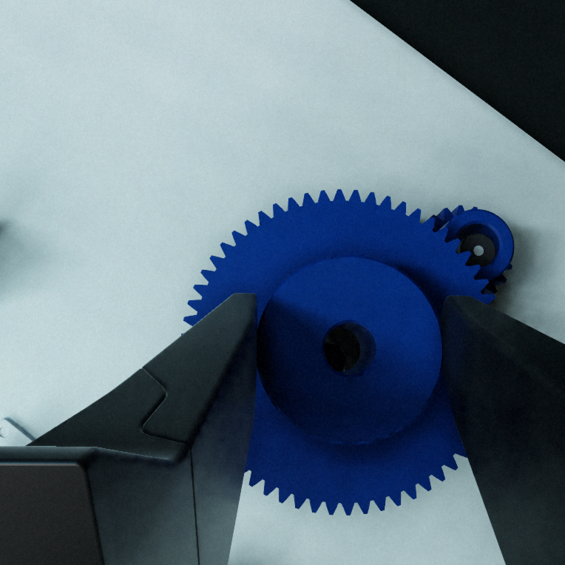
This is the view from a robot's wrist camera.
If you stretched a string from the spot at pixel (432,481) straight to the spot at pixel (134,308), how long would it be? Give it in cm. 8.1 centimeters
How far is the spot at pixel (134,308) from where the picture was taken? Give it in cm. 14.8 centimeters
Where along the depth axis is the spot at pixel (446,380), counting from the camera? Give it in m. 0.105 meters
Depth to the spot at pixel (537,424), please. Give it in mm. 75 millimeters
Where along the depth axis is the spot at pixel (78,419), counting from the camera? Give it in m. 0.062 meters
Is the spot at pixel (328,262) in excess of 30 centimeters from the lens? no
